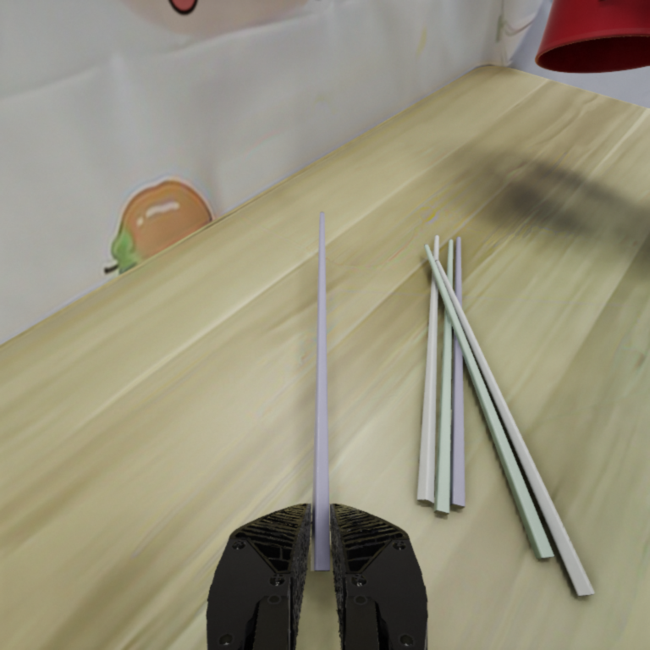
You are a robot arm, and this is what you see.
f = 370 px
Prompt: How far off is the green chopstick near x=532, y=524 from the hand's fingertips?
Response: roughly 12.3 centimetres

